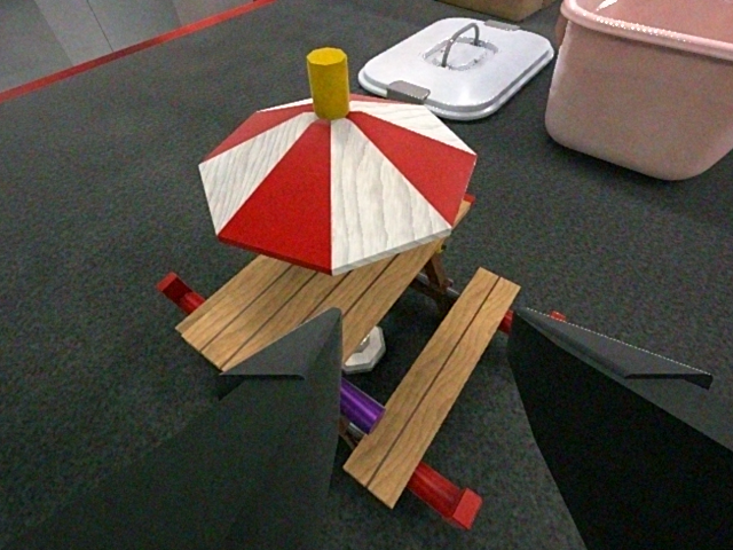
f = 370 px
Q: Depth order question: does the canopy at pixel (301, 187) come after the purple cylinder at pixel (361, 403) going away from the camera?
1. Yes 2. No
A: 2.
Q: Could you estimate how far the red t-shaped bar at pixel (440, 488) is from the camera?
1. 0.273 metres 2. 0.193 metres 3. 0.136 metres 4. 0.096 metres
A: 2.
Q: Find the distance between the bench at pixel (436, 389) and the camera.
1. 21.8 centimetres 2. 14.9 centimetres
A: 1.
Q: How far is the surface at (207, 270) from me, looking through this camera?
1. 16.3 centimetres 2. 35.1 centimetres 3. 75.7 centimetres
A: 2.
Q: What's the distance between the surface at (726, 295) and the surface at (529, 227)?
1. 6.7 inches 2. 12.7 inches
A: 1.
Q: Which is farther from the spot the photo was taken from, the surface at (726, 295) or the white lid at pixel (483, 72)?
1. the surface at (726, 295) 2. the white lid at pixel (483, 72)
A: 2.
